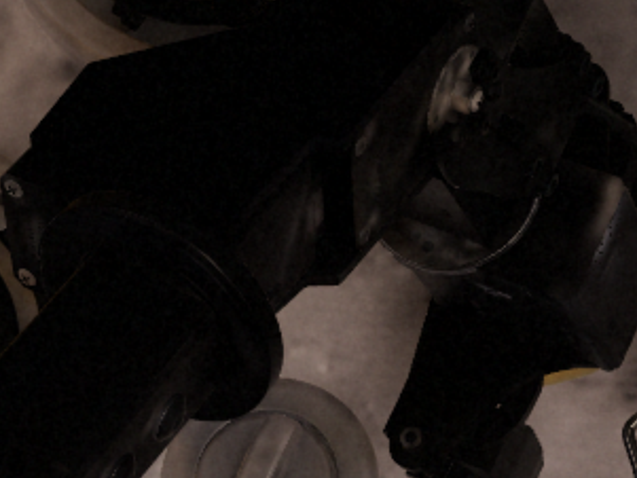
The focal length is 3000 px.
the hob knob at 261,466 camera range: 73.4cm.
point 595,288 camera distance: 62.4cm.
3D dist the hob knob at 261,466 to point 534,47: 17.0cm.
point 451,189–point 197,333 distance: 9.5cm.
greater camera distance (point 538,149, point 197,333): Point 538,149.
